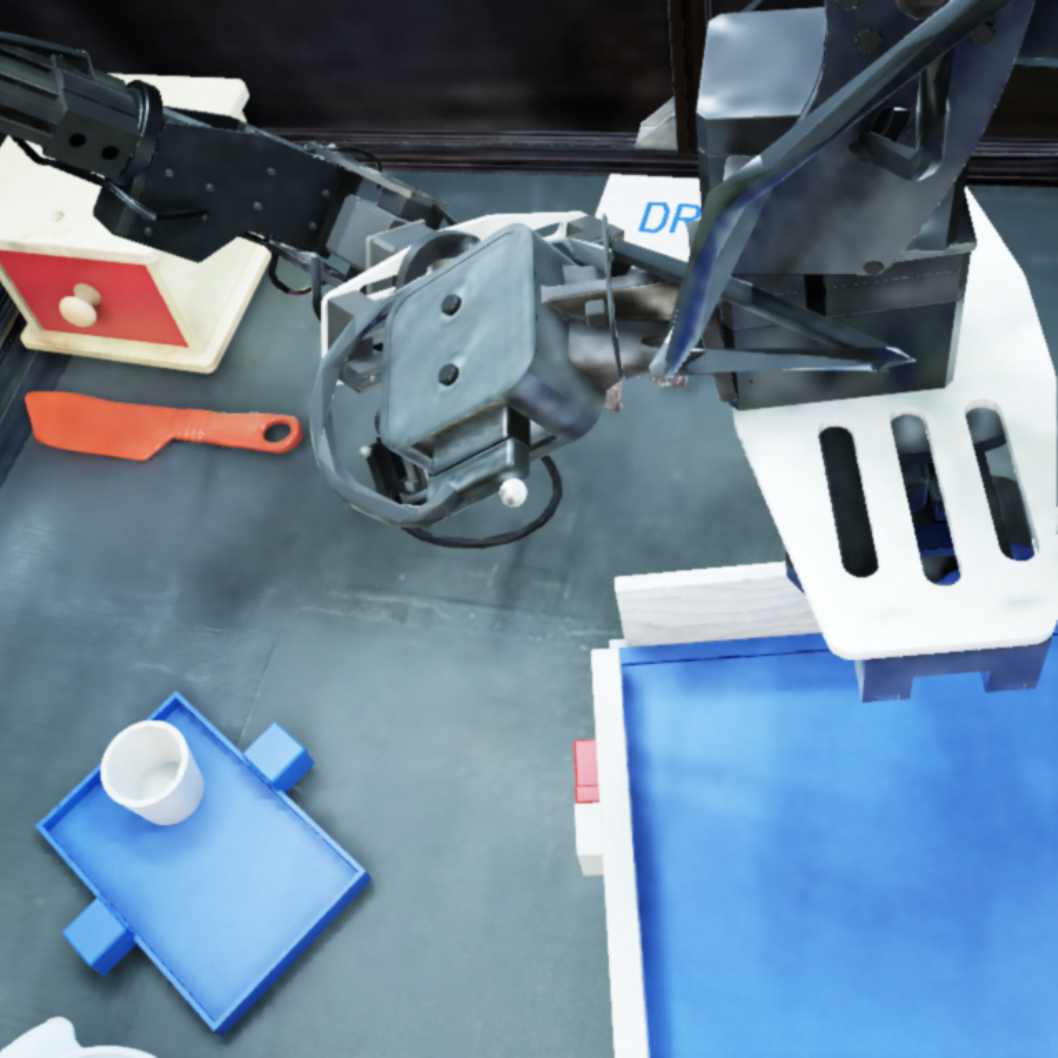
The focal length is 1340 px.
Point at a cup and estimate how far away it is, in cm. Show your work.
Location: (132, 769)
Endpoints: (126, 728), (174, 823)
Span in the image = √((174 − 126)² + (823 − 728)²) = 106 px
Actual span ≈ 5.4 cm
Distance from the camera = focal length × actual span / span in the image = 1340 × 5.4 / 106 = 68.3 cm
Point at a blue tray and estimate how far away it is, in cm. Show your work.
Location: (254, 911)
Endpoints: (93, 969), (304, 746)
Span in the image = √((304 − 93)² + (969 − 746)²) = 307 px
Actual span ≈ 14.4 cm
Distance from the camera = focal length × actual span / span in the image = 1340 × 14.4 / 307 = 62.9 cm
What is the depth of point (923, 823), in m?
0.368
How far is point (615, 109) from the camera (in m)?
0.852
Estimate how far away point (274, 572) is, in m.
0.759
